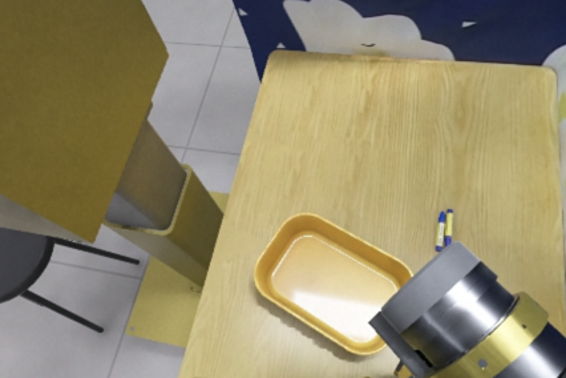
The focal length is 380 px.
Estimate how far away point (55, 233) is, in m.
0.446
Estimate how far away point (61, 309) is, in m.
1.252
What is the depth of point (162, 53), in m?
0.540
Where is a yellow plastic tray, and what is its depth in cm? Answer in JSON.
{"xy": [298, 270], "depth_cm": 67.8}
